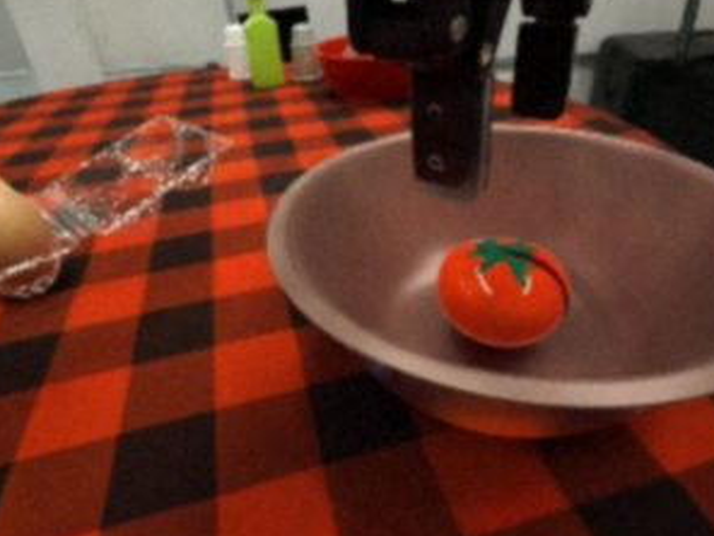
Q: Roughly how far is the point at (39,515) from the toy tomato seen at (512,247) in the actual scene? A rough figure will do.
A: 9 in
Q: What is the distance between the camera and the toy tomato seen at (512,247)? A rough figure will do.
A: 9 in
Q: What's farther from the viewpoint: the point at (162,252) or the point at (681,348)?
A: The point at (162,252)
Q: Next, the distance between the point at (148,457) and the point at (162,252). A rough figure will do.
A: 6 in
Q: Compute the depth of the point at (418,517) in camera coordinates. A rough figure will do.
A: 7 in
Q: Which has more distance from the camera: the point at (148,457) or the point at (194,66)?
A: The point at (194,66)
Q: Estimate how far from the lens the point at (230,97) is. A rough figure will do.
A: 25 in
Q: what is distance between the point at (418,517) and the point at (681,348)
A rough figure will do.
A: 5 in
